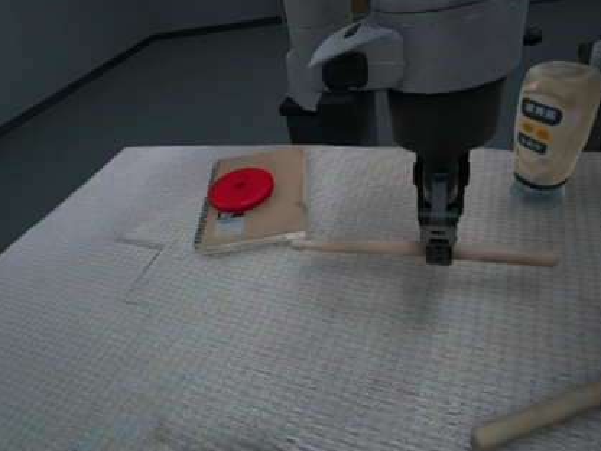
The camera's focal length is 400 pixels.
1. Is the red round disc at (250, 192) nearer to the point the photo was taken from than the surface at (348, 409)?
no
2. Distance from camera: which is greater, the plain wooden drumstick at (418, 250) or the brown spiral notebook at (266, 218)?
the brown spiral notebook
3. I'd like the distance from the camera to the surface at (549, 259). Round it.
approx. 14 inches
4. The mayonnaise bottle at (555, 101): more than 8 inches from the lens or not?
yes
